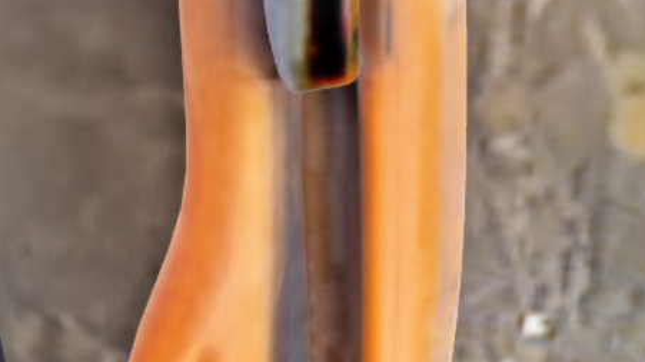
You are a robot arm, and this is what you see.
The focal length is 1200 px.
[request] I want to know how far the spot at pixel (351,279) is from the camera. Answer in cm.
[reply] 15.6 centimetres.
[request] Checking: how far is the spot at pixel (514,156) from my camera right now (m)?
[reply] 0.163 metres.
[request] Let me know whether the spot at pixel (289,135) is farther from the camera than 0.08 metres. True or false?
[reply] True.
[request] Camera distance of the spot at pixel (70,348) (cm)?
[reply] 18.0 centimetres.
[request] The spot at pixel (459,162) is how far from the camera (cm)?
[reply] 14.5 centimetres.
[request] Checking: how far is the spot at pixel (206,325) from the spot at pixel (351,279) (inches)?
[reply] 0.8 inches.
